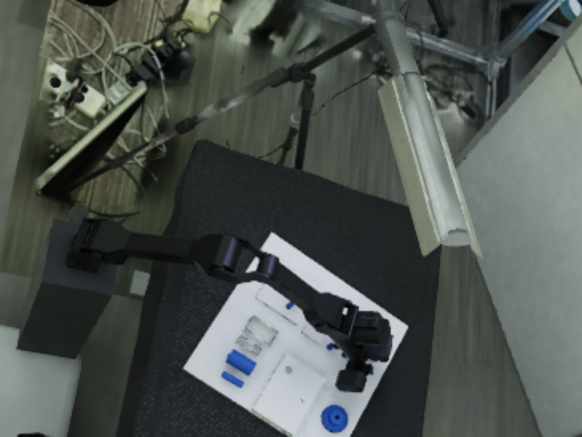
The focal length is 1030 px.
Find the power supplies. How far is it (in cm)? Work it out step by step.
Pixel: (165, 69)
Opposite edges: (135, 66), (195, 59)
Size in the image = √((195 − 135)² + (66 − 59)²) = 60 px
Physical size ≈ 18.9 cm
Depth = focal length × physical size ÷ size in the image = 1030 × 18.9 ÷ 60 = 324.4 cm
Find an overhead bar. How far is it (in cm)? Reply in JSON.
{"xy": [428, 150], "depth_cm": 164.2}
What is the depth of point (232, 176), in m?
2.334
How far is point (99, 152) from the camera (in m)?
2.956
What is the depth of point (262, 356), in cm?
223.6
